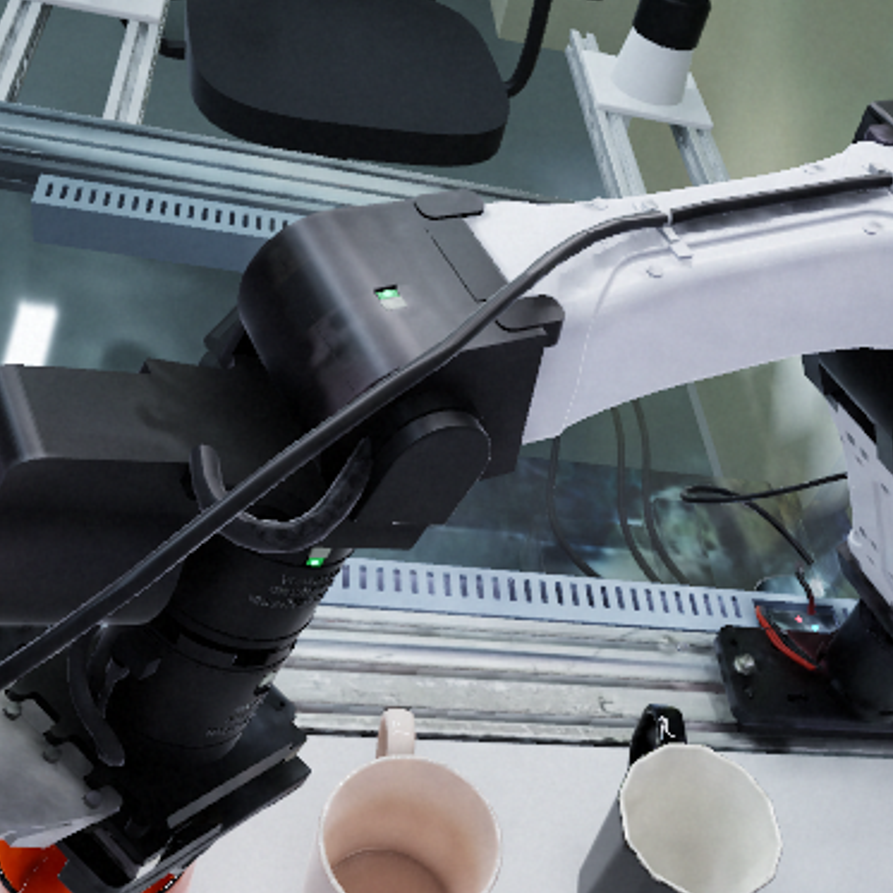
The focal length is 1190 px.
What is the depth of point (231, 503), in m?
0.24
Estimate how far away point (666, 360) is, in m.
0.38
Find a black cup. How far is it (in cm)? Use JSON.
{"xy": [719, 836], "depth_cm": 63.4}
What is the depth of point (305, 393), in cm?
31.8
